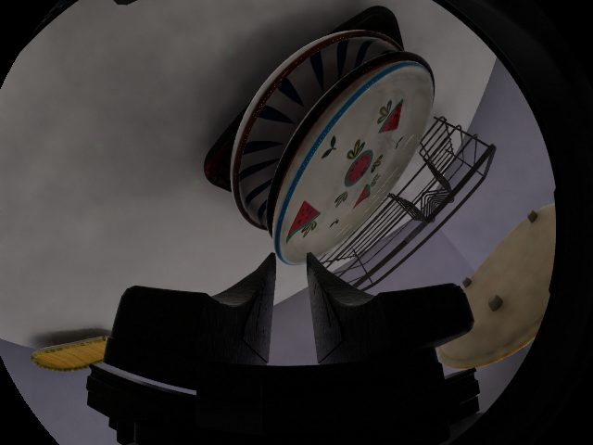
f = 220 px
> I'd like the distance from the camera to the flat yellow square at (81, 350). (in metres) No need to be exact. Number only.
0.24
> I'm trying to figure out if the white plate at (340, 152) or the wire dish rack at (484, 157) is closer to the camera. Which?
white plate
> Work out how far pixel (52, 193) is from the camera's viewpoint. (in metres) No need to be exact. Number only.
0.10
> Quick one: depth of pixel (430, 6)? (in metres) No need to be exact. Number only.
0.12
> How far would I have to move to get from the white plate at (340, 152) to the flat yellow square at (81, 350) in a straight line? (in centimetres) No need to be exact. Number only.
55
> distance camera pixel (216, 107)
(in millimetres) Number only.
138
